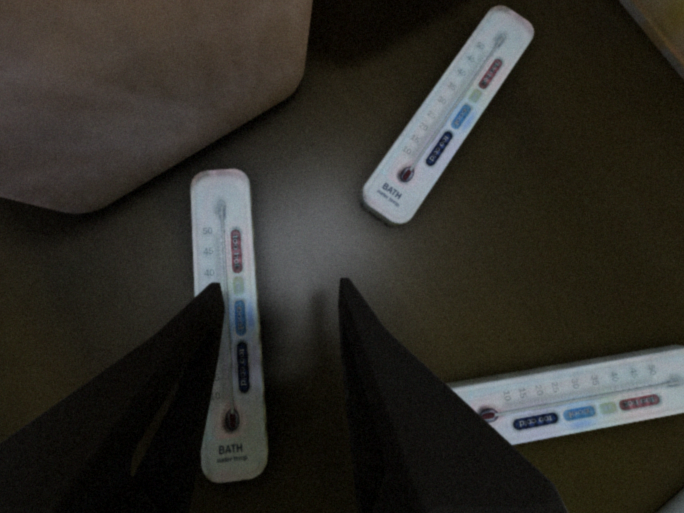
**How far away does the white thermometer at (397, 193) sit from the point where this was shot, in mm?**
177 millimeters.

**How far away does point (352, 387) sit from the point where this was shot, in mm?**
104 millimeters.

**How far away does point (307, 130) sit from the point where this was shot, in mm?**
180 millimeters.

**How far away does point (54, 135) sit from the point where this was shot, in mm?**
93 millimeters.

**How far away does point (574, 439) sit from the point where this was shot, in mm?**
196 millimeters.

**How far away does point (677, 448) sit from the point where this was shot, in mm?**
206 millimeters.

